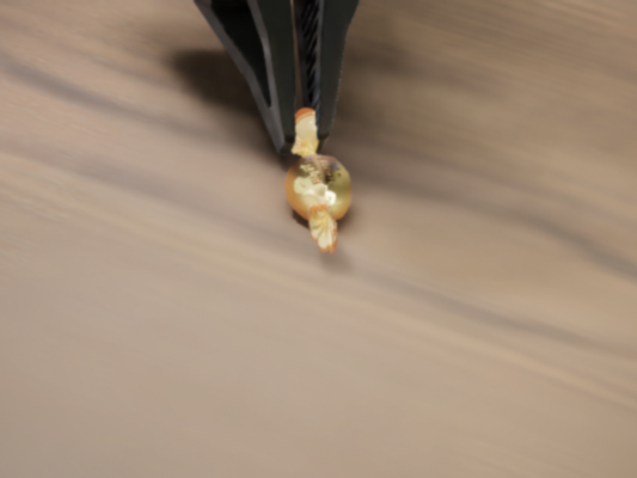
Input: In the actual world, the gold wrapped candy at x=330, y=200 is how far from the point at x=38, y=252? Measure in cm. Roughly is fine. Return JSON.
Output: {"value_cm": 9}
Input: Estimate the distance from the camera to the gold wrapped candy at x=330, y=200. Measure in cm. Roughly is fine. Return JSON.
Output: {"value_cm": 83}
Input: From the camera's point of view, is the point at x=247, y=268 more than 200 cm away? Return JSON.
Output: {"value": false}
Input: In this picture, how far from the camera is the point at x=524, y=322? Measure in cm. Roughly is fine. Return JSON.
Output: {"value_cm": 81}
Input: Say the depth of the point at x=432, y=61. Measure in cm. Roughly is fine. Return JSON.
Output: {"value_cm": 94}
Input: Depth estimate for the point at x=100, y=391, please. Measure in cm. Roughly is fine. Return JSON.
Output: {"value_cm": 75}
Input: From this vantage point, how far off is the point at x=267, y=265? Measure in cm. Roughly is fine. Return JSON.
Output: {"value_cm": 82}
Input: How long would a straight line from the point at x=524, y=322 to the point at x=544, y=472 be? Measure in cm. Roughly is fine. Return JSON.
Output: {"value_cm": 7}
